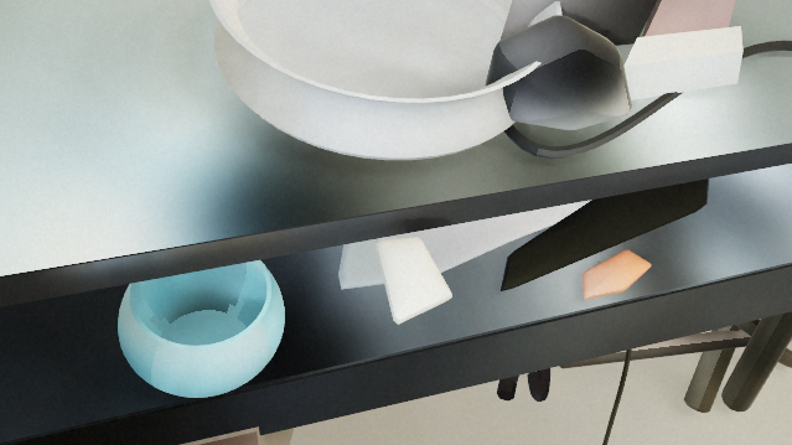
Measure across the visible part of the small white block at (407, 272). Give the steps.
Real span ≈ 2.8 cm
Endpoints: (384, 284), (433, 260)
Apparent span = √((433 - 384)² + (284 - 260)²) = 55 px
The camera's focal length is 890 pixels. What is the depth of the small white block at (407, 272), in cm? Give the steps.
Distance = focal length × real span / apparent span = 890 × 2.8 / 55 = 45.3 cm
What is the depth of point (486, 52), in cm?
59.7
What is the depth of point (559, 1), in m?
0.551
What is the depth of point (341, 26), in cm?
59.7
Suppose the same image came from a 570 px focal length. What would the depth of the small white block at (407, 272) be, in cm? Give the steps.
Distance = focal length × real span / apparent span = 570 × 2.8 / 55 = 29.0 cm
